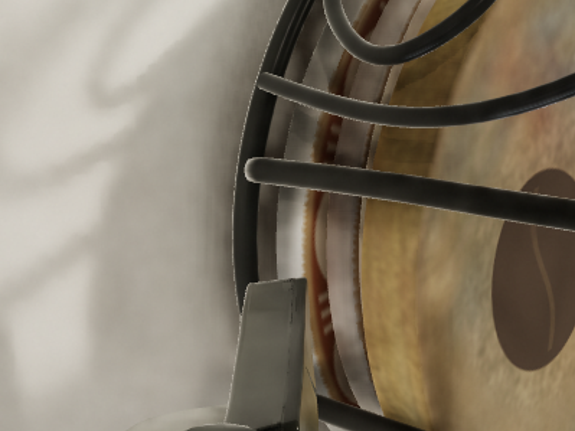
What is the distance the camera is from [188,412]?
134mm

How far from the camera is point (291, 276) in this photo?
0.183 meters

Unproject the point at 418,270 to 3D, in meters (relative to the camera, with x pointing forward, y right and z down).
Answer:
(0.164, 0.017, 0.007)

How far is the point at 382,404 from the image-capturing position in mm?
178

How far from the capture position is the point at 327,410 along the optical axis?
0.184 metres

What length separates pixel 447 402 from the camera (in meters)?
0.174

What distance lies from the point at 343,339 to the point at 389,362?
1.6 cm

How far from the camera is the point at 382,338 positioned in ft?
0.562

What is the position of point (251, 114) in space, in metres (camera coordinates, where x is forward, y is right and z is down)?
(0.181, -0.005, -0.014)

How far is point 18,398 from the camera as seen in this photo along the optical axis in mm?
171

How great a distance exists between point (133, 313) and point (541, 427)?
0.064 metres

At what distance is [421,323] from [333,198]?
0.080ft

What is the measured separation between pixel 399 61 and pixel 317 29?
0.136 feet

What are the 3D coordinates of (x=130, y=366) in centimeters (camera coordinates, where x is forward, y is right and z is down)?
(18.4, -2.2, 2.1)

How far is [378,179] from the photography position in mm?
164

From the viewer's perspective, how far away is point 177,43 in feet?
0.587
